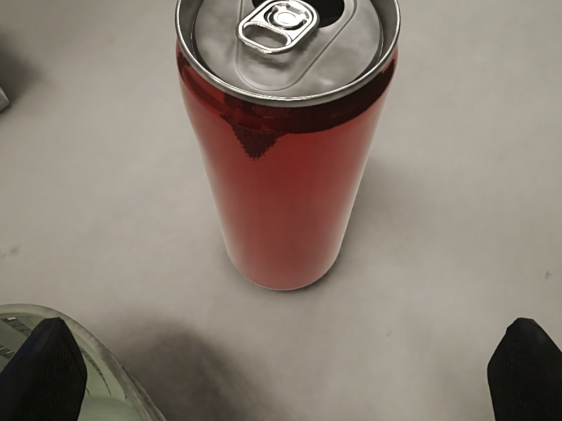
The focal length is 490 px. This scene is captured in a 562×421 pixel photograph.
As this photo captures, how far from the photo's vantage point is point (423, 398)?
0.217m

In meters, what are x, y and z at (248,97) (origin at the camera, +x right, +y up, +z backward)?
(-0.007, 0.025, -0.106)

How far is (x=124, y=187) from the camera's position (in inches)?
10.35

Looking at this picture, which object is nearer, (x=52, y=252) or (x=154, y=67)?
(x=52, y=252)

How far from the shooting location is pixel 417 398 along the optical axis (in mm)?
217

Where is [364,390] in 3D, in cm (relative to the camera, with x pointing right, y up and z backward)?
(3.8, -8.1, -21.9)

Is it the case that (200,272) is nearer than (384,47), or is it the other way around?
(384,47)

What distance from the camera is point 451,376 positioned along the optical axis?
0.221m

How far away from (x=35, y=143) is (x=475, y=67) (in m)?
0.266

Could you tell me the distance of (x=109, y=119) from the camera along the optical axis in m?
0.282

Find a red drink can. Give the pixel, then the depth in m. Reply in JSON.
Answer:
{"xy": [298, 127], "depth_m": 0.112}

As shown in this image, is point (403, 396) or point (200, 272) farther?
point (200, 272)

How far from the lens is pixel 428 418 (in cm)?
21.4

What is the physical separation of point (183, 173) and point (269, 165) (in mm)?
150

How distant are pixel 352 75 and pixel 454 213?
0.165 m

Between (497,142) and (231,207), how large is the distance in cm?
18.5

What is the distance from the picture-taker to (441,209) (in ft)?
0.847

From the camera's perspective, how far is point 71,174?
26.6 centimetres
